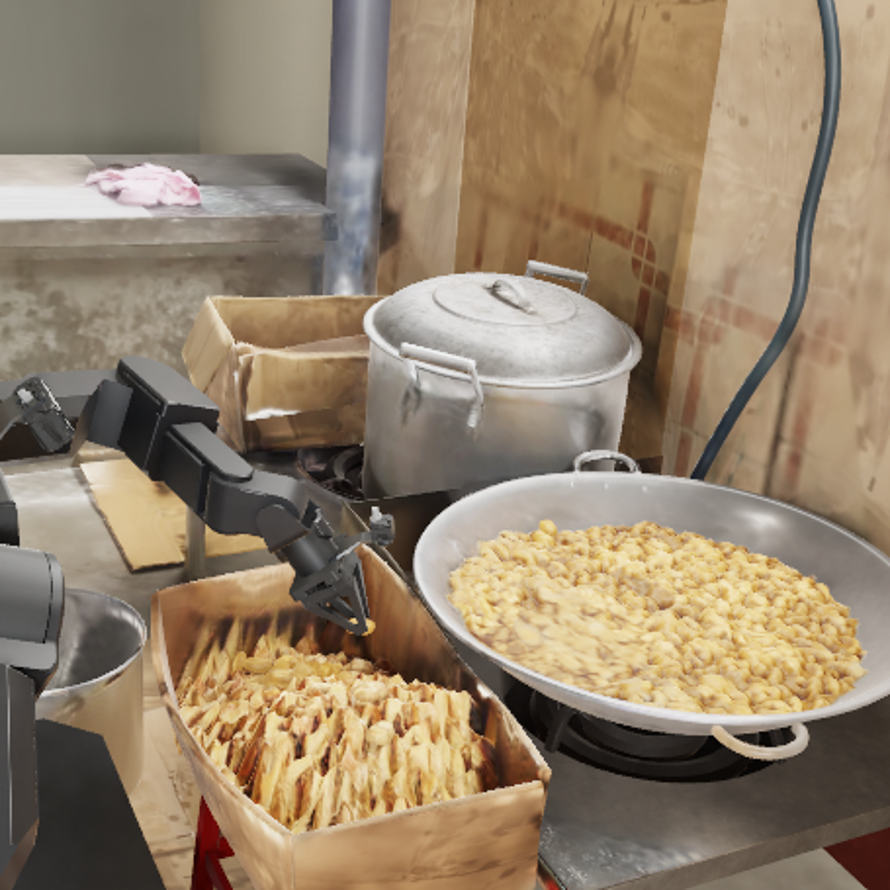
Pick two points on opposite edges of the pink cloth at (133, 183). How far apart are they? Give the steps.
Physical size ≈ 25.2 cm
Edge pixels: (86, 182), (197, 185)
Size in pixels = √((197 − 86)² + (185 − 182)²) = 111 px
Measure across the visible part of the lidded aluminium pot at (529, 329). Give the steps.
Physical size ≈ 38.7 cm
Edge pixels: (371, 318), (629, 336)
Size in pixels = √((629 − 371)² + (336 − 318)²) = 259 px
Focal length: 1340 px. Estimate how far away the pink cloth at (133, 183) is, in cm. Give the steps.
Depth = focal length × physical size / size in pixels = 1340 × 25.2 / 111 = 304.2 cm
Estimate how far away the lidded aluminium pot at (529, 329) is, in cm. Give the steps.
Depth = focal length × physical size / size in pixels = 1340 × 38.7 / 259 = 200.2 cm
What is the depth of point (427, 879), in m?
1.30
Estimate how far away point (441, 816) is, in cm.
126.1
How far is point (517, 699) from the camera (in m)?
1.79
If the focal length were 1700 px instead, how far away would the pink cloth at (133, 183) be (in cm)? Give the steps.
Depth = focal length × physical size / size in pixels = 1700 × 25.2 / 111 = 385.9 cm
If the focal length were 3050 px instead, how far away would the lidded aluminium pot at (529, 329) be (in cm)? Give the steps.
Depth = focal length × physical size / size in pixels = 3050 × 38.7 / 259 = 455.7 cm
